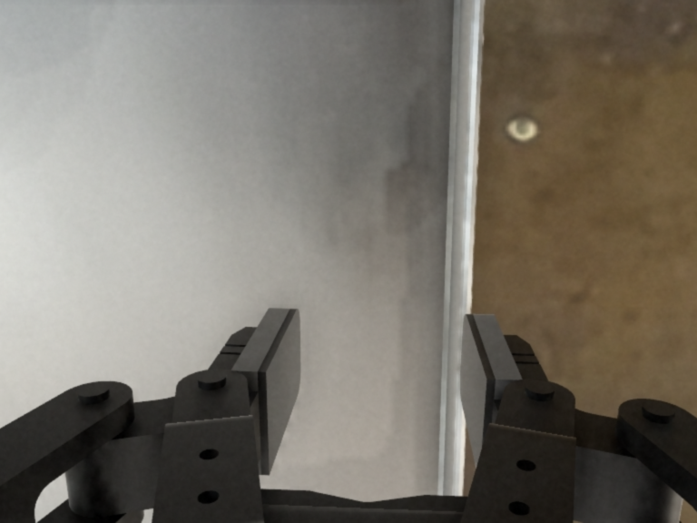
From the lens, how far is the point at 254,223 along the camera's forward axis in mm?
189

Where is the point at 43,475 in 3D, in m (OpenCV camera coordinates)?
(-0.043, 0.030, 0.094)

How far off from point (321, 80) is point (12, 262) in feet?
0.349

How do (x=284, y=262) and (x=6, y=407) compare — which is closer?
(x=284, y=262)

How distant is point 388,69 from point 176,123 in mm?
60

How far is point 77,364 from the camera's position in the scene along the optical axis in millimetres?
207

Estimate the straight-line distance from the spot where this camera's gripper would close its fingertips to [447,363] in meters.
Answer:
0.047

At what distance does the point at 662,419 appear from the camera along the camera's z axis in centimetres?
10.2

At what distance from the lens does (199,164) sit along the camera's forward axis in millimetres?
186

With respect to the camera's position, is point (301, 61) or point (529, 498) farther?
point (301, 61)

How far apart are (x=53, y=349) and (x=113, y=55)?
9.0cm

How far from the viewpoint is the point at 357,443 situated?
0.679 ft

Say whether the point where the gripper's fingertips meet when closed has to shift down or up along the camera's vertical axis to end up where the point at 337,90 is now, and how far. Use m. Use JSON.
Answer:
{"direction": "up", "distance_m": 0.069}

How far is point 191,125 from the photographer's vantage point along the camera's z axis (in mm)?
183

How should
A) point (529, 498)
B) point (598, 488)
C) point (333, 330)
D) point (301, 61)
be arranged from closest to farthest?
point (529, 498), point (598, 488), point (301, 61), point (333, 330)

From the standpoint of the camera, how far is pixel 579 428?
110 millimetres

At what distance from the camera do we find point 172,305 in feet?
0.651

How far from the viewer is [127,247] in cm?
19.4

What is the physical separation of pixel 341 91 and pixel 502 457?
11.9 centimetres

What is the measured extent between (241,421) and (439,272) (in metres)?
0.106

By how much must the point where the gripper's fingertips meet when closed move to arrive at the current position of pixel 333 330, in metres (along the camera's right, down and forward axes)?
(-0.012, -0.002, 0.043)

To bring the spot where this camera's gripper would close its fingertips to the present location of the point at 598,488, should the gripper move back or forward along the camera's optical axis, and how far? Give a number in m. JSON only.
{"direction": "back", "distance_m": 0.049}

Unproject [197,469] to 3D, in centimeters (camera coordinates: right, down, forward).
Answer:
(-1.9, 2.6, 8.2)

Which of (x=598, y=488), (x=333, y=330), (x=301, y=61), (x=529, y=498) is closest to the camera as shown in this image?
(x=529, y=498)

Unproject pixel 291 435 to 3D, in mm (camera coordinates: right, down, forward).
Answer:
(-18, 55, 208)

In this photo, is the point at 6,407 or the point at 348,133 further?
the point at 6,407
